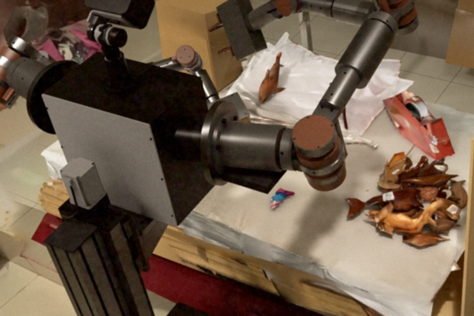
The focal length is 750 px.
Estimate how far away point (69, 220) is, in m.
1.576
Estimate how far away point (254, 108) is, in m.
2.394
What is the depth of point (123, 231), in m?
1.584
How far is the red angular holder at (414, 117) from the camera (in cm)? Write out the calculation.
Real size ≈ 26.9 cm
Edge pixels: (390, 97), (452, 155)
Size in pixels = √((452 - 390)² + (155 - 97)²) = 85 px
Depth = focal length · real size / size in pixels = 750 · 26.9 / 85 = 237.4 cm
